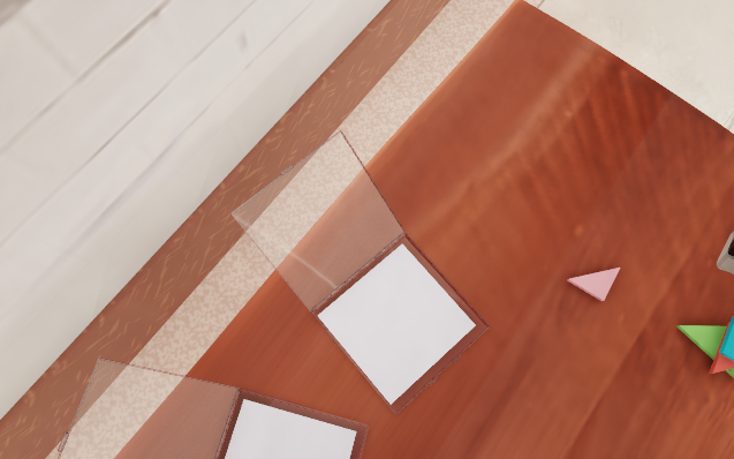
<question>Estimate how far from the lens the clear plastic tangram case at (378, 310) is.</question>
<answer>43.9 cm</answer>
<question>How far away from the viewer does the point at (335, 320) sit?</question>
<answer>43.5 cm</answer>
<question>What's the depth of the point at (432, 329) in this frame?</question>
<answer>43.6 cm</answer>
<question>Find the distance between the point at (411, 341) and the camera.</question>
<answer>43.3 cm</answer>
